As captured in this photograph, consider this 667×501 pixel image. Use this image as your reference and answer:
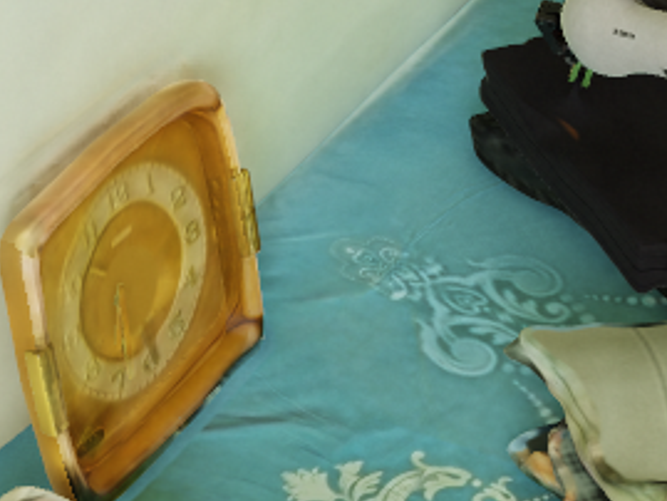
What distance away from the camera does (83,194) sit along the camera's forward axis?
1534 millimetres

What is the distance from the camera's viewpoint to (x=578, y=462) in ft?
5.521

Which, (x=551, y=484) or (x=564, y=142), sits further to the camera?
(x=564, y=142)

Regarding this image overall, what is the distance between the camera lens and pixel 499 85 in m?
2.012

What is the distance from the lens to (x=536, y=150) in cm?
197.5

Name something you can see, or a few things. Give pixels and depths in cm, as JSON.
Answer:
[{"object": "square framed wall clock", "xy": [122, 378], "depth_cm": 165.7}]

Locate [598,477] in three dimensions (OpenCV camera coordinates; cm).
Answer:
(23.8, 20.3, 165.6)

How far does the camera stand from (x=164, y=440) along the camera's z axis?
1717 millimetres

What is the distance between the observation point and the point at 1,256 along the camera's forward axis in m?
1.501

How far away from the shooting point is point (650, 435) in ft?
5.471

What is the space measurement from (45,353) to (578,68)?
707 mm

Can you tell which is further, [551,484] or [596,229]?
[596,229]

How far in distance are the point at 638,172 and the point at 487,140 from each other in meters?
0.211

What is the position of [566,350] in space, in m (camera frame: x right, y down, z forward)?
(0.220, 0.095, 1.743)

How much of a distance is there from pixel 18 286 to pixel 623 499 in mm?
559

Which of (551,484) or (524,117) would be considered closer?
(551,484)

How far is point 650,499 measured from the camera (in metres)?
1.608

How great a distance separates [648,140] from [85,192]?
2.246 feet
